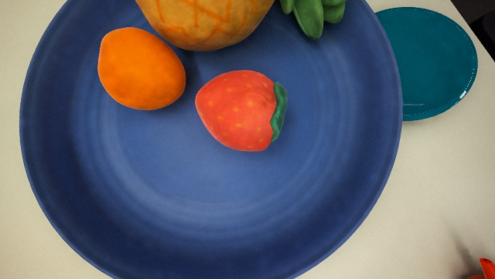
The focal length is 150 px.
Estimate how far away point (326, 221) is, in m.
0.101
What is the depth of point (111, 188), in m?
0.120
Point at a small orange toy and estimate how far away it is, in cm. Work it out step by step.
Location: (134, 74)
Edges: (141, 29), (141, 109)
Apparent size = 109 - 29 = 80 px
Real size ~ 5.0 cm
Distance = focal length * real size / apparent size = 150 * 5.0 / 80 = 9.4 cm
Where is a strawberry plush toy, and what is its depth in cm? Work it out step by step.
Location: (223, 109)
Edges: (195, 99), (283, 119)
Apparent size = sqrt((283 - 195)**2 + (119 - 99)**2) = 90 px
Real size ~ 5.0 cm
Distance = focal length * real size / apparent size = 150 * 5.0 / 90 = 8.3 cm
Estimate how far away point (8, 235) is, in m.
0.127
